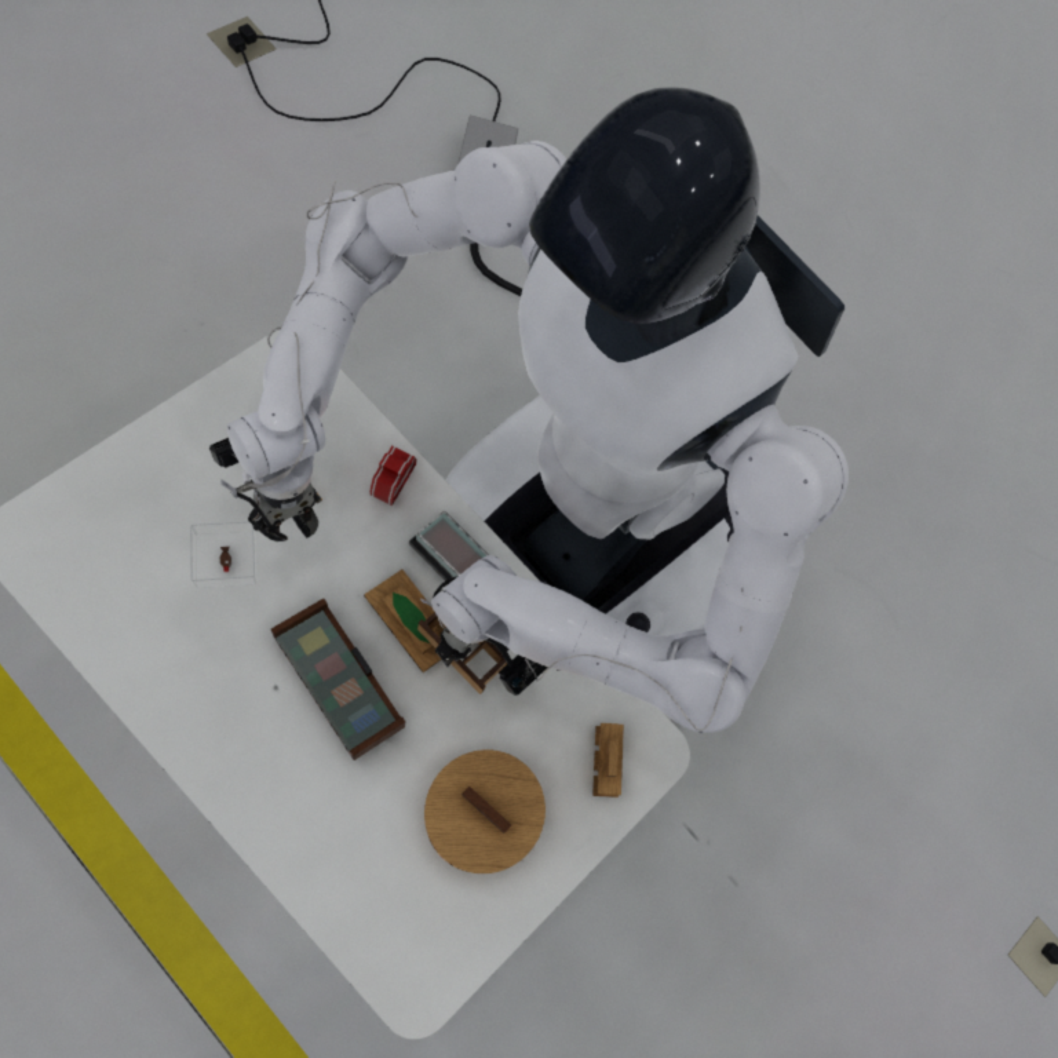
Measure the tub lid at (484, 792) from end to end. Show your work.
Real size ≈ 17.5 cm
Endpoints: (484, 749), (484, 873)
Size in the image = 873 - 749 = 124 px
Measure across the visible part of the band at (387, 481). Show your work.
Real size ≈ 8.7 cm
Endpoints: (379, 499), (403, 452)
Size in the image = √((403 - 379)² + (499 - 452)²) = 53 px
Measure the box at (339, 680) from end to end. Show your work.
Real size ≈ 23.1 cm
Endpoints: (296, 613), (380, 742)
Size in the image = √((380 - 296)² + (742 - 613)²) = 154 px
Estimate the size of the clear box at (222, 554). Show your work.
Real size ≈ 9.8 cm
Endpoints: (222, 523), (224, 586)
Size in the image = √((224 - 222)² + (586 - 523)²) = 63 px
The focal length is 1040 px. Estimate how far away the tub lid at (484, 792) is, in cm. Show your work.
Distance = focal length × real size / size in the image = 1040 × 17.5 / 124 = 146.8 cm
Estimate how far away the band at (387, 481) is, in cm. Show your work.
Distance = focal length × real size / size in the image = 1040 × 8.7 / 53 = 170.7 cm
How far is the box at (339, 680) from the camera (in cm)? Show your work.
Distance = focal length × real size / size in the image = 1040 × 23.1 / 154 = 156.0 cm
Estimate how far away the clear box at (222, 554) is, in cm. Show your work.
Distance = focal length × real size / size in the image = 1040 × 9.8 / 63 = 161.8 cm
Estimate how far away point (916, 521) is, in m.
2.745
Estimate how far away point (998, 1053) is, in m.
2.319
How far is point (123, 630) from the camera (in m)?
1.537
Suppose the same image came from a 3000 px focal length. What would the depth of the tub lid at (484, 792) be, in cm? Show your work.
Distance = focal length × real size / size in the image = 3000 × 17.5 / 124 = 423.4 cm
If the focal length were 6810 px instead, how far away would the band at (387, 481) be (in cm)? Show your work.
Distance = focal length × real size / size in the image = 6810 × 8.7 / 53 = 1117.9 cm
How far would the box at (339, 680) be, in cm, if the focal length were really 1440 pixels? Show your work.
Distance = focal length × real size / size in the image = 1440 × 23.1 / 154 = 216.0 cm
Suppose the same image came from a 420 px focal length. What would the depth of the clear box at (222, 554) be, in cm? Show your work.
Distance = focal length × real size / size in the image = 420 × 9.8 / 63 = 65.3 cm
